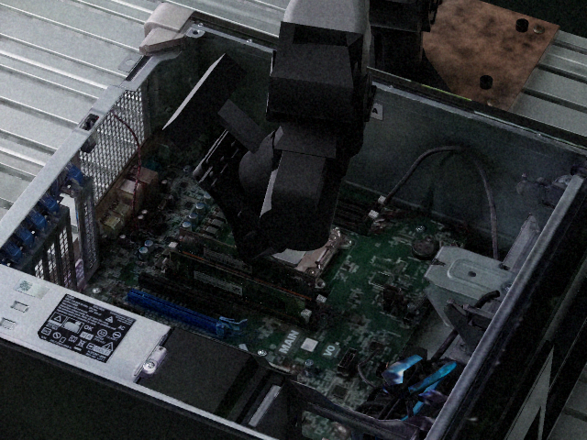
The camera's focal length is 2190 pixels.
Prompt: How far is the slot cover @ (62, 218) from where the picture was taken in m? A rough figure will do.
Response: Roughly 1.9 m.

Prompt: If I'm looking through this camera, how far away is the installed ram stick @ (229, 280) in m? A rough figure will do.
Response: Roughly 1.9 m.

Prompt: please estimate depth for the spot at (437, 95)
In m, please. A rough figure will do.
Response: Roughly 1.9 m.

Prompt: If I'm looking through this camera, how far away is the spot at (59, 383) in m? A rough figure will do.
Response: Roughly 1.7 m.

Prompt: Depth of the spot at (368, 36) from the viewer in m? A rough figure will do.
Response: Roughly 1.7 m.

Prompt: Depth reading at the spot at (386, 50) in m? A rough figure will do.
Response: Roughly 2.1 m.

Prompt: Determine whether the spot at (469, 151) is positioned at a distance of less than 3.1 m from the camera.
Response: Yes.

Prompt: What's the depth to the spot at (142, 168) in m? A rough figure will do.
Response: Roughly 2.0 m.

